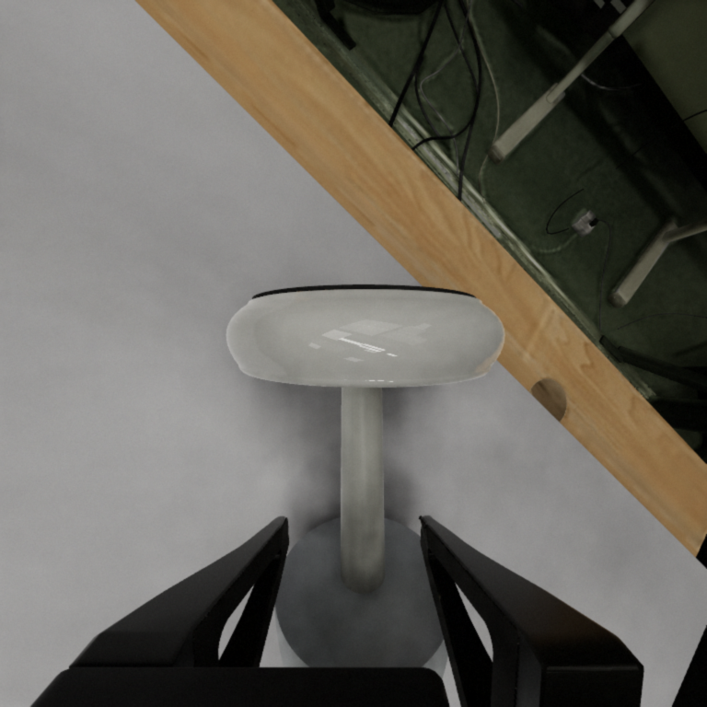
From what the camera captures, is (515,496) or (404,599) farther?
(515,496)

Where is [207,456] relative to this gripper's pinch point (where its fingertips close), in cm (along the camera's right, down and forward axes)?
(-9.4, -1.5, 4.5)

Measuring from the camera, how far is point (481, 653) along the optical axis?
0.274 ft

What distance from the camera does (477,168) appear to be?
35.56 inches

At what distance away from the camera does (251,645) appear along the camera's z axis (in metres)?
0.085

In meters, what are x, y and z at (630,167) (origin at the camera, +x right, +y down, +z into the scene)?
(1.133, -0.763, 1.059)

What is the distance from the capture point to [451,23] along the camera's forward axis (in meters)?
0.909

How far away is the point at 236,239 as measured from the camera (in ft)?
0.579

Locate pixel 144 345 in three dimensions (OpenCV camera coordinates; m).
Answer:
(-0.130, -0.005, 0.162)

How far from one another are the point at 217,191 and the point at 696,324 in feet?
5.867

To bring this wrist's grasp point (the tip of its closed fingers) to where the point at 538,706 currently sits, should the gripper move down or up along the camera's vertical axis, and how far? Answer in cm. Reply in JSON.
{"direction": "up", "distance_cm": 1.7}

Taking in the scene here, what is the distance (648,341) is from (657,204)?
586 millimetres

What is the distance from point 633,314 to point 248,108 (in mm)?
1441

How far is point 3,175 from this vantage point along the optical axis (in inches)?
5.96

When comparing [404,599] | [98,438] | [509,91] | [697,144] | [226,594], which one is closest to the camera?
[226,594]

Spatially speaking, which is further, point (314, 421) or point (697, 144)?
point (697, 144)

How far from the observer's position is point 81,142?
6.32 inches

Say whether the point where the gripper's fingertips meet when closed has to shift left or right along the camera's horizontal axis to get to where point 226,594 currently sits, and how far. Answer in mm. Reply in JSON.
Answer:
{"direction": "left", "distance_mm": 32}

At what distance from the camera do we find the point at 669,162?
111.0 cm

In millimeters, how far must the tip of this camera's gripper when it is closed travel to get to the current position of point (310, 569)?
46

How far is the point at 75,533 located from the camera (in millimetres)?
149

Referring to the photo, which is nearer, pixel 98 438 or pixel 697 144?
pixel 98 438

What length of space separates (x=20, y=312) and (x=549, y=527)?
0.400 metres

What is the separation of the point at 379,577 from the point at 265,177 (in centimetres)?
25.4

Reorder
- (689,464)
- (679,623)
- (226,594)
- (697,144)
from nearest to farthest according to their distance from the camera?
(226,594) → (679,623) → (689,464) → (697,144)

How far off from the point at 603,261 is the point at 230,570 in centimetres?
142.8

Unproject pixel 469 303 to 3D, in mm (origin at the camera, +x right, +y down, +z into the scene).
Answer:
(38, -16, 84)
